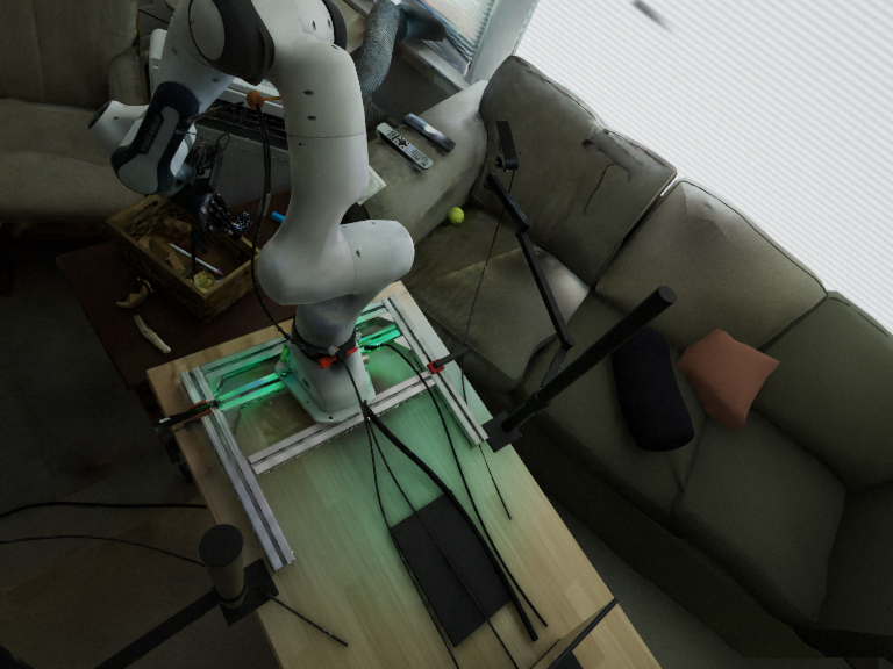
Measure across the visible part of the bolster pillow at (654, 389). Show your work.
True size ≈ 18.6 cm
Edges: (618, 400), (676, 383)
Size in pixels = √((676 − 618)² + (400 − 383)²) = 60 px
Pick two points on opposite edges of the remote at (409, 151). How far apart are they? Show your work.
True size ≈ 20.9 cm
Edges: (377, 126), (429, 168)
Size in pixels = √((429 − 377)² + (168 − 126)²) = 67 px
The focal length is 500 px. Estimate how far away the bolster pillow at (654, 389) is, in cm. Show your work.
Depth = focal length × true size / size in pixels = 500 × 18.6 / 60 = 155.0 cm
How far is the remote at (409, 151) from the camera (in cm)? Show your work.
Depth = focal length × true size / size in pixels = 500 × 20.9 / 67 = 156.0 cm
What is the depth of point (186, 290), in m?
1.166
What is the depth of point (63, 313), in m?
1.695
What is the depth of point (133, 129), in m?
0.882
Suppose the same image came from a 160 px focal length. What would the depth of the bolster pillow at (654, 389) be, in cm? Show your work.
Depth = focal length × true size / size in pixels = 160 × 18.6 / 60 = 49.6 cm
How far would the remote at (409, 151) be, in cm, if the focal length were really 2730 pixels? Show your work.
Depth = focal length × true size / size in pixels = 2730 × 20.9 / 67 = 851.6 cm
